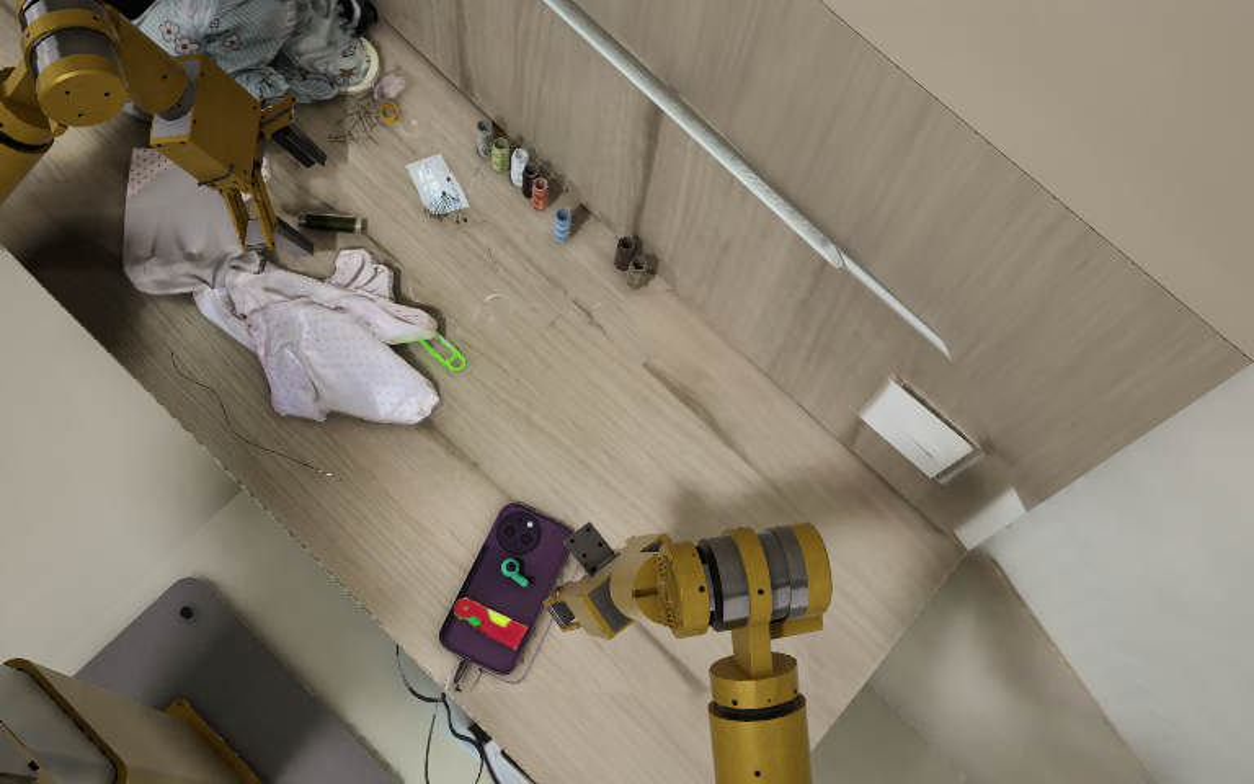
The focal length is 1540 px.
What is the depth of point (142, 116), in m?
1.549
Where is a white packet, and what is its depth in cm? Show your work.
Pixel: (428, 188)
Endpoints: (425, 158), (449, 212)
Span in the image = √((449 − 425)² + (212 − 158)²) = 59 px
True span ≈ 6.3 cm
Depth = focal length × true span / span in the image = 1540 × 6.3 / 59 = 164.4 cm
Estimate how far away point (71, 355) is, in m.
2.266
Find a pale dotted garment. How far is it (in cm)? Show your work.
Pixel: (340, 314)
Endpoints: (124, 237), (434, 386)
Span in the image = √((434 − 124)² + (386 − 237)²) = 344 px
True span ≈ 34.2 cm
Depth = focal length × true span / span in the image = 1540 × 34.2 / 344 = 153.1 cm
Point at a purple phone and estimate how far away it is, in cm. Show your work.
Pixel: (523, 533)
Endpoints: (471, 661), (544, 516)
Span in the image = √((544 − 471)² + (661 − 516)²) = 162 px
True span ≈ 15.1 cm
Depth = focal length × true span / span in the image = 1540 × 15.1 / 162 = 143.5 cm
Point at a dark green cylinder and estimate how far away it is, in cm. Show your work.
Pixel: (332, 224)
Endpoints: (299, 220), (362, 225)
Span in the image = √((362 − 299)² + (225 − 220)²) = 63 px
True span ≈ 6.3 cm
Depth = focal length × true span / span in the image = 1540 × 6.3 / 63 = 154.0 cm
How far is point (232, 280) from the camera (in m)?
1.486
